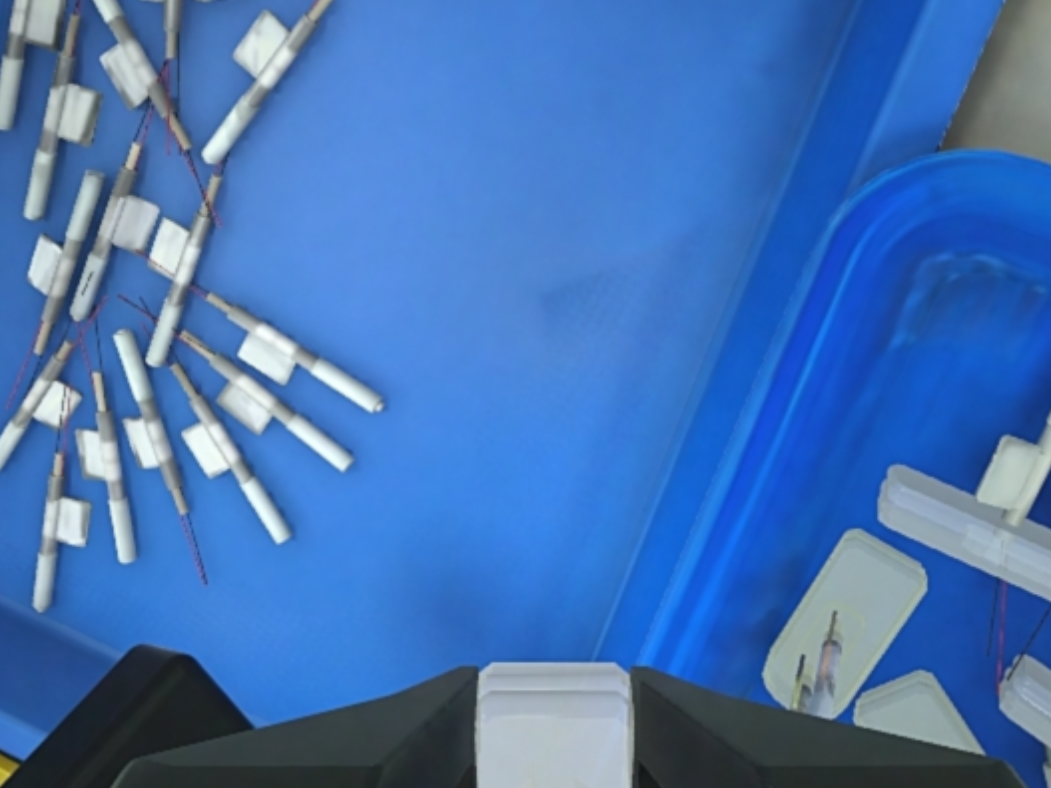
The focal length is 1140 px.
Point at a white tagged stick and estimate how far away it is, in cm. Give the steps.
Location: (126, 216)
Edge pixels: (103, 214), (151, 232)
Span in pixels = sqrt((151 - 103)^2 + (232 - 214)^2) = 51 px
Physical span: about 1.3 cm
Distance = focal length * physical span / span in pixels = 1140 * 1.3 / 51 = 29.1 cm
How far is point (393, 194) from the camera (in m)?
0.29
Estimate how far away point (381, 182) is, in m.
0.29
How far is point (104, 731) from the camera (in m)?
0.20
